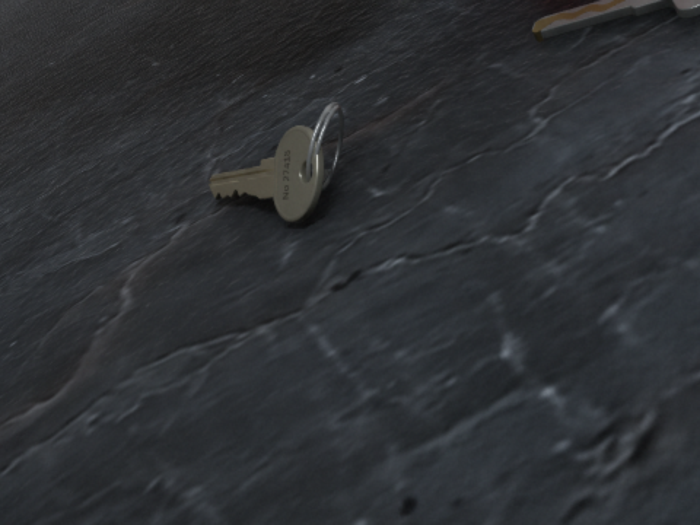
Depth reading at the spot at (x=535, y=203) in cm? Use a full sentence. From where the picture was taken, the spot at (x=535, y=203) is about 15.3 cm away.
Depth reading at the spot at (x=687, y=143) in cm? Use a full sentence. From where the picture was taken, the spot at (x=687, y=143) is about 14.6 cm away.
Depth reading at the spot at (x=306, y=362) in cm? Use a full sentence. From where the picture was taken, the spot at (x=306, y=362) is about 14.8 cm away.
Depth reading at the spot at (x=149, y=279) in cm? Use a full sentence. From where the picture was taken, the spot at (x=149, y=279) is about 19.9 cm away.
